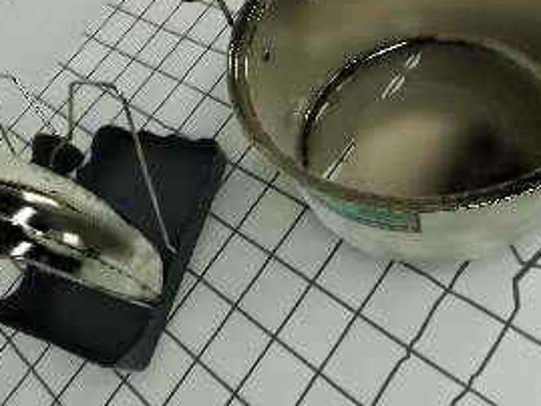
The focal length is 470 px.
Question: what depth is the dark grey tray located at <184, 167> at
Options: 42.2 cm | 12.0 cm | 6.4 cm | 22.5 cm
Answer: 42.2 cm

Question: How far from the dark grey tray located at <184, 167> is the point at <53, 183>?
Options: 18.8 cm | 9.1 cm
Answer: 18.8 cm

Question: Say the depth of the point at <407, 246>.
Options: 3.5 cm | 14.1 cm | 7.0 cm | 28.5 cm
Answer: 28.5 cm

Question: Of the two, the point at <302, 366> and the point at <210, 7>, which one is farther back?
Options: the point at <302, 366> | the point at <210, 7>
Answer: the point at <210, 7>

